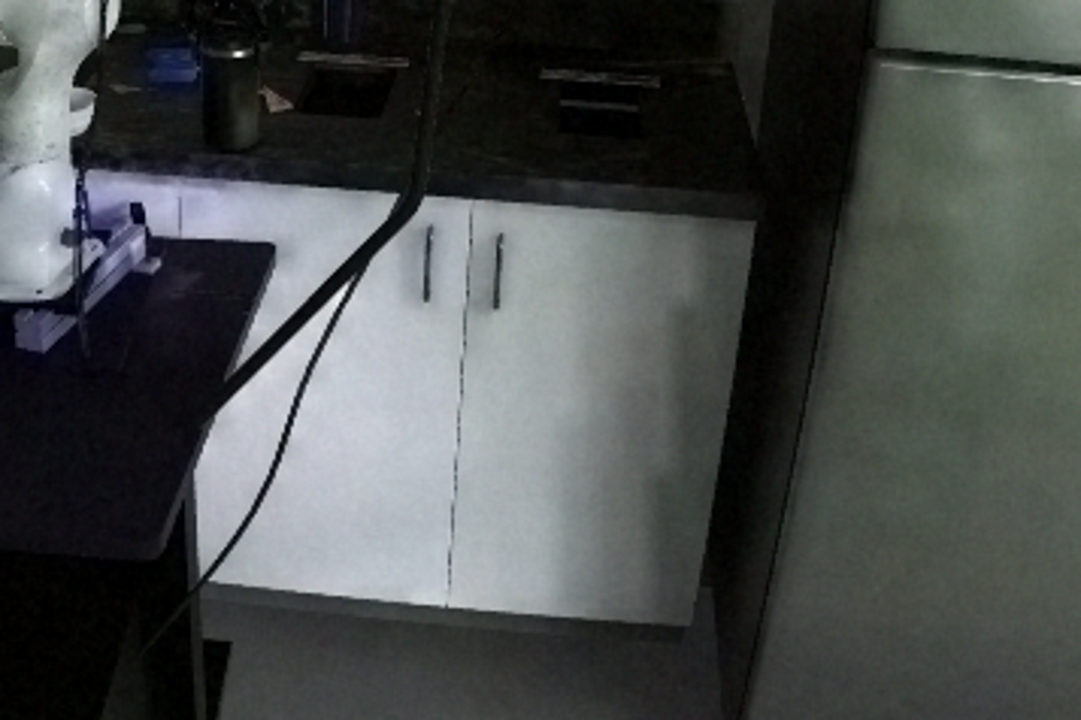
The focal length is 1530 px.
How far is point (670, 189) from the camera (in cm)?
207.3
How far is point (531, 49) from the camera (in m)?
2.606
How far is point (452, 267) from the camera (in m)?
2.171
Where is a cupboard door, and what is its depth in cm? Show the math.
Pixel: (561, 352)
Edges: (460, 403), (725, 424)
Size in pixels = √((725 - 460)² + (424 - 403)²) = 266 px
True size ≈ 39.7 cm
Depth = focal length × true size / size in pixels = 1530 × 39.7 / 266 = 228.3 cm
